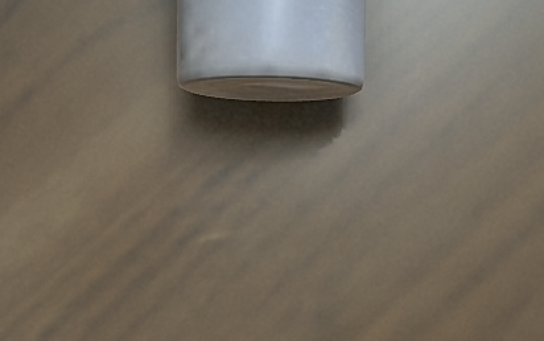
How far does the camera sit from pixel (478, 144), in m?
0.174 metres.
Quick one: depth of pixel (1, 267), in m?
0.176 metres.
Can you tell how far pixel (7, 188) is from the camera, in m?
0.177 metres.
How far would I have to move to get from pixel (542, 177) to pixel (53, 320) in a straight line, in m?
0.104 metres.
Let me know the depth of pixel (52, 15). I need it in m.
0.179 metres.
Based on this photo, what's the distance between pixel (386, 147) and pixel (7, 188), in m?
0.078 metres.
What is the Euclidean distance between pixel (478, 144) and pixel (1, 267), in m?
0.100 metres.
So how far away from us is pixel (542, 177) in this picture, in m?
0.173 metres.
